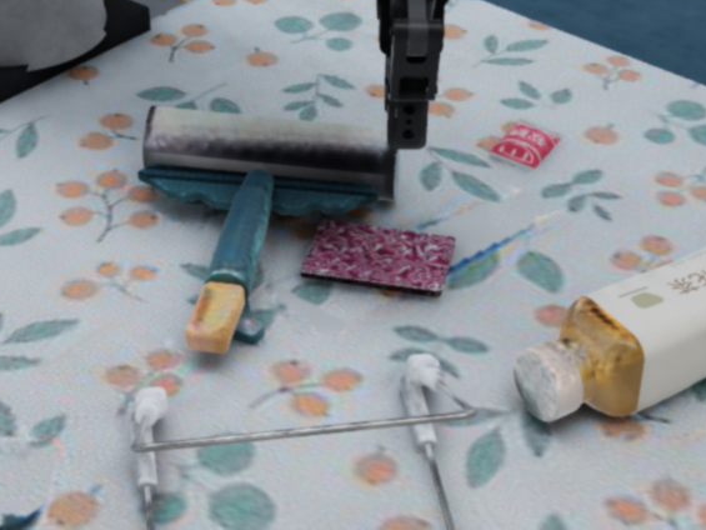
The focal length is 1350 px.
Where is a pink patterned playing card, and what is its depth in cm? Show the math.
Location: (374, 256)
Edges: (311, 245), (448, 264)
Apparent size = sqrt((448 - 311)^2 + (264 - 245)^2) = 138 px
Real size: about 8.6 cm
Distance from the camera = focal length * real size / apparent size = 1350 * 8.6 / 138 = 84.1 cm
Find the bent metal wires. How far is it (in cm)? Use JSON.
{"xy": [144, 476], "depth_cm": 67.0}
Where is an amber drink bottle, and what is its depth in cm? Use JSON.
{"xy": [704, 318], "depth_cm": 72.8}
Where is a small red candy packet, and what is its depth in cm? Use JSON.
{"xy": [536, 144], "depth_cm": 94.6}
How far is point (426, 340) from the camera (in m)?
0.781
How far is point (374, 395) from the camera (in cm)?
74.1
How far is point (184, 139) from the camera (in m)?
0.870
